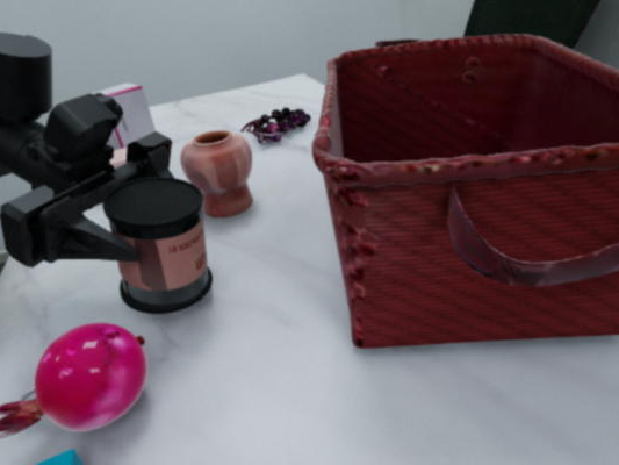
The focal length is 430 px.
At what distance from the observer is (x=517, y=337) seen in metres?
0.353

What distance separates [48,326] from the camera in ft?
1.457

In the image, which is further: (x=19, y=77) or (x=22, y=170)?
(x=22, y=170)

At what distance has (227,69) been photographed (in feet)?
6.156

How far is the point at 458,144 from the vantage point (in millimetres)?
607

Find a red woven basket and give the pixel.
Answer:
(458, 212)

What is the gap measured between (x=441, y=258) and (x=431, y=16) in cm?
177.5

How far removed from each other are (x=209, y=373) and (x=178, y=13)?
5.672ft

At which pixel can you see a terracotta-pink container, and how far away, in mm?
(227, 155), 542 mm

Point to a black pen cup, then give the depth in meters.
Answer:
(152, 228), 0.360 meters

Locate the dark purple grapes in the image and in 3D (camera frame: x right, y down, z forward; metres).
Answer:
(286, 115), at (-0.047, -0.233, 0.863)

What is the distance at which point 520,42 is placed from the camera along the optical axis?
1.738 feet

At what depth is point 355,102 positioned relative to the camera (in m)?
0.587

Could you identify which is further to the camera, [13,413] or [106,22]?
[106,22]

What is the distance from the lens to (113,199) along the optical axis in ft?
1.277

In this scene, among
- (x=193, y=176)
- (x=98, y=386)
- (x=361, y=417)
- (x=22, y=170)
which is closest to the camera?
(x=98, y=386)

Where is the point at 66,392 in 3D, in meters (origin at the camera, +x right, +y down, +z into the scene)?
(-0.167, 0.109, 0.293)

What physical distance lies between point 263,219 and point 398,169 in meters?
0.340

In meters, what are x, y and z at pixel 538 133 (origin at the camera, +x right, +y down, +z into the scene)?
(0.261, -0.113, 0.499)

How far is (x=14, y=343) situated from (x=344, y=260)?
35.0 centimetres

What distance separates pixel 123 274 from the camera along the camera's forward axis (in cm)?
40.3
